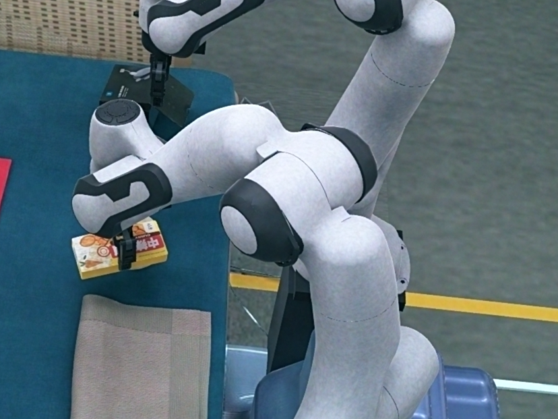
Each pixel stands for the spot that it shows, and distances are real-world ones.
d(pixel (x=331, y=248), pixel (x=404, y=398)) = 0.9 ft
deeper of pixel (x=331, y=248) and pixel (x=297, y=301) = pixel (x=297, y=301)
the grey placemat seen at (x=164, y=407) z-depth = 6.5 ft
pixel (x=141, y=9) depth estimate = 6.7 ft
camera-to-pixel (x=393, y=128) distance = 6.1 ft
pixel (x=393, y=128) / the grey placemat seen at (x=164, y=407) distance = 2.0 ft
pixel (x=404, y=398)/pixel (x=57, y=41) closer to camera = pixel (x=404, y=398)
